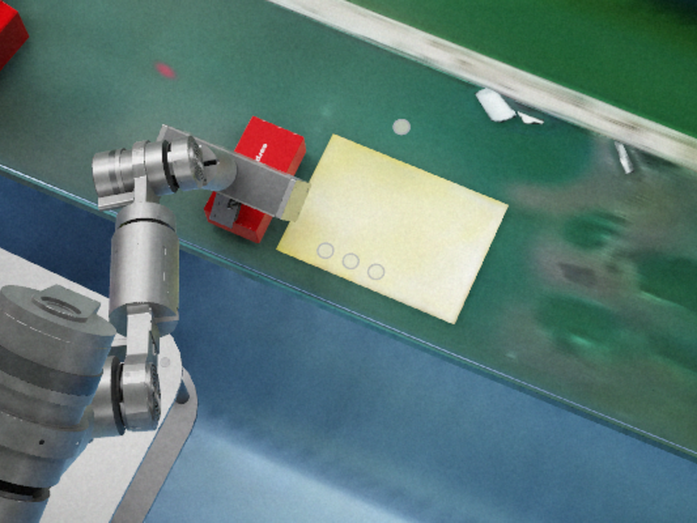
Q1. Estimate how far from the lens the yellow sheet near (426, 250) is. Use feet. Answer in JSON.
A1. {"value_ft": 6}

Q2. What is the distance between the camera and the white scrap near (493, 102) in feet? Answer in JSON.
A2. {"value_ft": 7}

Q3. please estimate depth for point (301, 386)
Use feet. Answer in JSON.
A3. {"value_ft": 8}

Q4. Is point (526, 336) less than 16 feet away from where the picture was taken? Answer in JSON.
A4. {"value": true}

